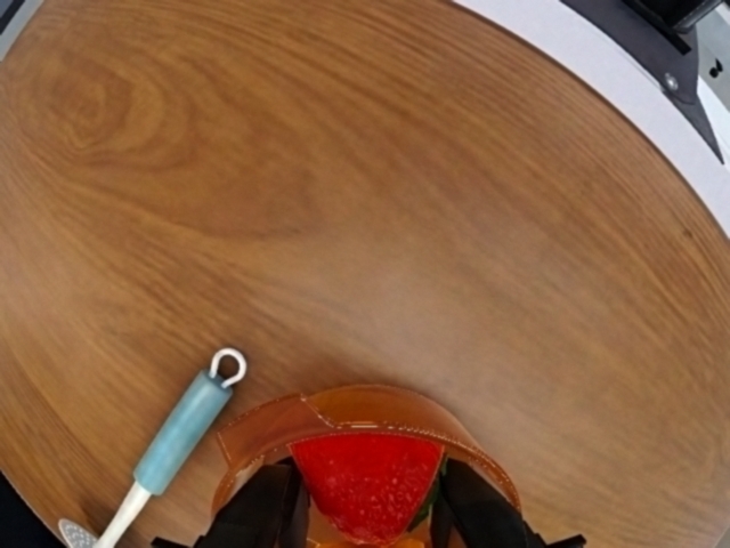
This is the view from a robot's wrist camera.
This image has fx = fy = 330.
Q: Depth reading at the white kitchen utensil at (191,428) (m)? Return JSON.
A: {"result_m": 0.092}
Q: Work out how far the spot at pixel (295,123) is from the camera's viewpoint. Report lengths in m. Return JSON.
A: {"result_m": 0.107}
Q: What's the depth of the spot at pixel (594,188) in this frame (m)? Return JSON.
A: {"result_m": 0.105}
